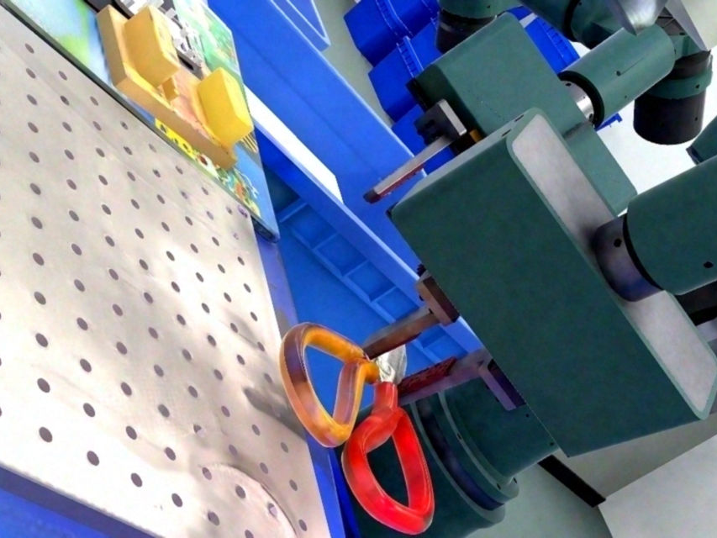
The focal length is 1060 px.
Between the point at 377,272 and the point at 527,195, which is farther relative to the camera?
the point at 377,272

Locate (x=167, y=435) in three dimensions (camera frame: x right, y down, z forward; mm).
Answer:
(-84, 73, 466)

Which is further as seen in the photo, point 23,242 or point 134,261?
point 134,261

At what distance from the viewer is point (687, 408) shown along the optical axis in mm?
461

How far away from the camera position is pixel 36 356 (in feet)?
1.370

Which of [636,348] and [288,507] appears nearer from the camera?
[636,348]

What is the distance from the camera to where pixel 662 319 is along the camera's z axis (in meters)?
0.473

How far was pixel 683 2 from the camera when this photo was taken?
492 mm

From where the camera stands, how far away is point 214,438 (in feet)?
1.638

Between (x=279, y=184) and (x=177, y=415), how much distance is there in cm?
73.3

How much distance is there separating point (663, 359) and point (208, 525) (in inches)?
8.24

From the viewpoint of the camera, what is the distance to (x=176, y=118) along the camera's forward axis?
26.49 inches

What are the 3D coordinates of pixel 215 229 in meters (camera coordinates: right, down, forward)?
(-0.088, -0.024, 0.649)

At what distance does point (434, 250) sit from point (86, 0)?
0.331 meters

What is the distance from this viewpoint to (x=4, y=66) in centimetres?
53.8

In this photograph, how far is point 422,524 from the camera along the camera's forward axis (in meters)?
0.478

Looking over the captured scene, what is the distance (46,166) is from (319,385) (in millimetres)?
969

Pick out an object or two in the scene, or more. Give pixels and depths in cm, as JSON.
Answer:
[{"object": "yellow block holder", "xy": [197, 118], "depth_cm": 69.9}, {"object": "colourful printed board", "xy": [83, 49], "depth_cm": 63.4}]
